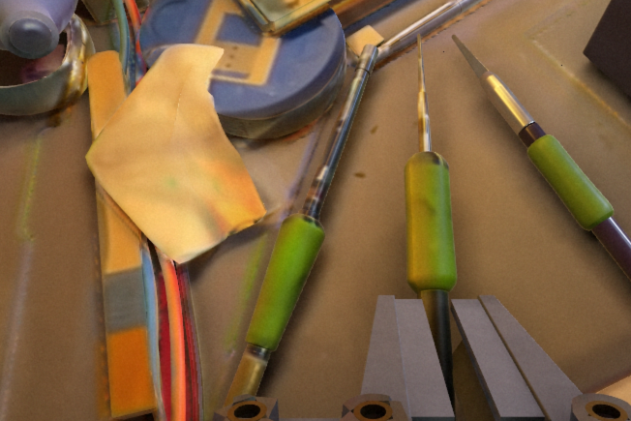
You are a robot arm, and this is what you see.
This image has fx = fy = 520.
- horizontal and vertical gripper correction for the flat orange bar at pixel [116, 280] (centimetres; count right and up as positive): (-9.7, 1.0)
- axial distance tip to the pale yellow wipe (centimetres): 3.4
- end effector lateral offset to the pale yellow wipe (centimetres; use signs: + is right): -7.4
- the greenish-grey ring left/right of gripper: left
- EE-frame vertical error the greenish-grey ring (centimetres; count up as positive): 6.3
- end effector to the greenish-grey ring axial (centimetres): 5.8
